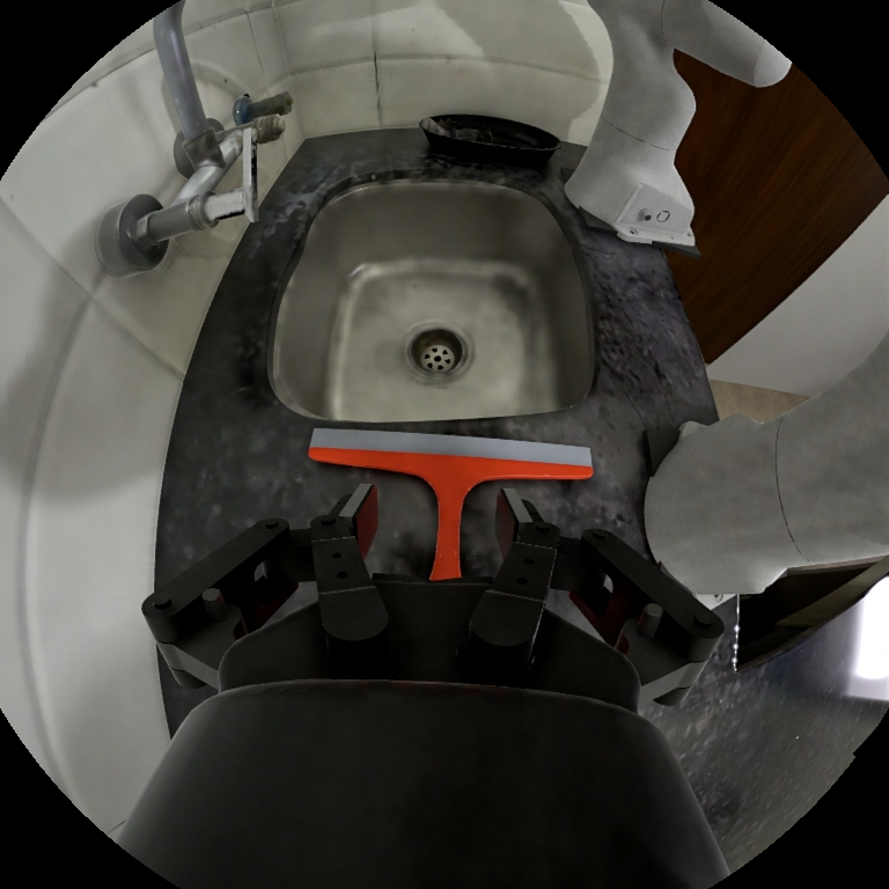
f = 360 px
(1) Along the tool's pointing axis, how far past the tip is the grey wall tap @ (119, 251) in cm?
Solution: 5
(2) Find the gripper displacement, left-right and up-down in the camera view, that aligns it with the tap handle. [cm] Count right and down as positive.
Solution: [-16, -19]
(3) Which direction and how far sideways to align the fingertips with the orange squeegee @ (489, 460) in cm? Use signs: + is right.
Solution: 4
(4) The orange squeegee: how far in front of the fingers, along the direction the hand points in cm?
Solution: 13
(5) What planar nudge makes the fingers point straight at the grey wall tap @ (119, 251) in cm? Use signs: + is right and down.
Solution: [-25, -17]
(6) Where does point (478, 480) sit laterally compared with the fingertips in cm? Count right as positive.
Solution: 3
(7) Along the approach axis only, how far from the fingertips to point (263, 269) in cm?
Solution: 26
(8) Quick sanity check: is point (311, 515) closer than 8 centimeters to the end effector tips?
Solution: No
